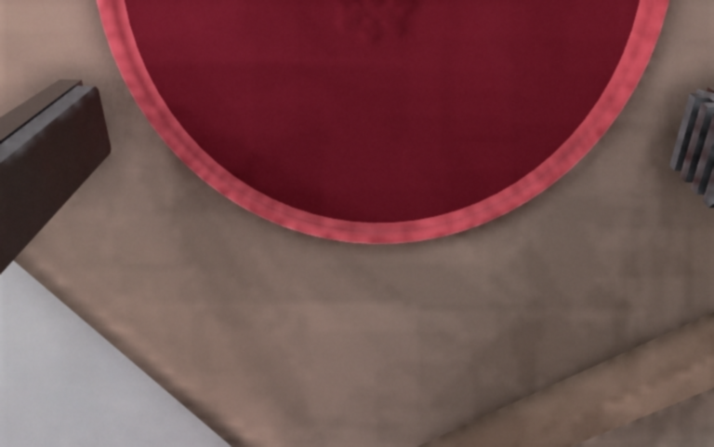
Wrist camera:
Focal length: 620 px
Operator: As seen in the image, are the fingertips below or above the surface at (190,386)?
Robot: Above
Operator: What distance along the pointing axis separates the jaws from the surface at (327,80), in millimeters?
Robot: 10 mm
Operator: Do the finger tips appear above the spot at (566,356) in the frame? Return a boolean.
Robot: True
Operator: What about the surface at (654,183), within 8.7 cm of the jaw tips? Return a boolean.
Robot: True
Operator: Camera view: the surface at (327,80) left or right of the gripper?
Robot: Left
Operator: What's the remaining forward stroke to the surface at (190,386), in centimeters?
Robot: 1.3 cm
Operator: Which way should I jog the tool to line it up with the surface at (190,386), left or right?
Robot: Left
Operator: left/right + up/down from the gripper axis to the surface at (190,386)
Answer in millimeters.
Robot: 46 mm to the left, 73 mm down
